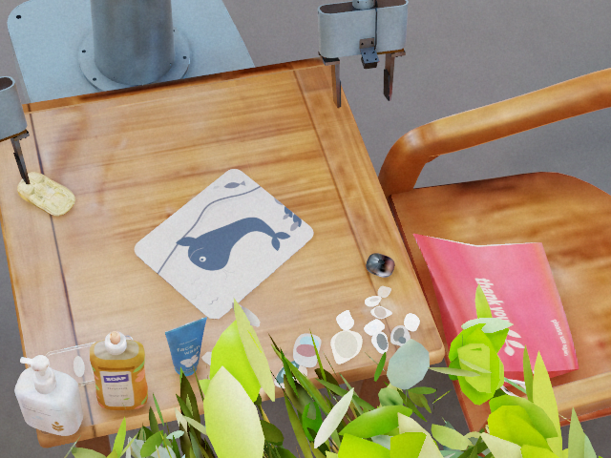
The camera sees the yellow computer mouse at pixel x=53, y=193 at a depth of 1.97 metres.
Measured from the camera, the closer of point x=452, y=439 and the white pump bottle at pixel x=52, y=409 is point x=452, y=439.
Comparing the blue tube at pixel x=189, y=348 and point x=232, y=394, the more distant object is the blue tube at pixel x=189, y=348.
